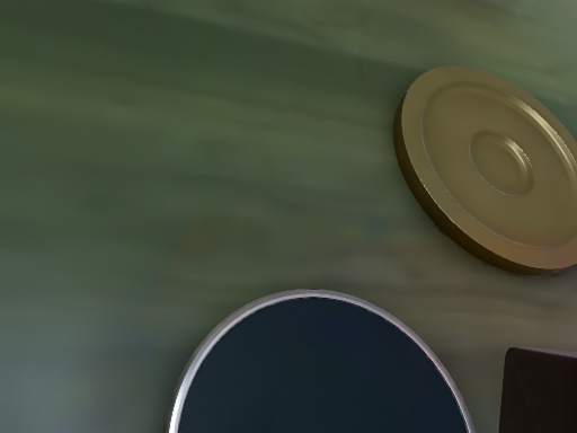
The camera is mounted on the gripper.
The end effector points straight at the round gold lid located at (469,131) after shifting 101 millimetres to the right and 21 millimetres up.
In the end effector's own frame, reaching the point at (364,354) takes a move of 42 millimetres to the right, 47 millimetres down and 114 millimetres forward.
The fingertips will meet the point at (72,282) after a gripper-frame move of 49 millimetres to the left, 17 millimetres down and 100 millimetres forward.
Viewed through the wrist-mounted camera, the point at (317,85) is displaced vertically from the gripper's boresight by 42 millimetres up.
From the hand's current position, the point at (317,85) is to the right.
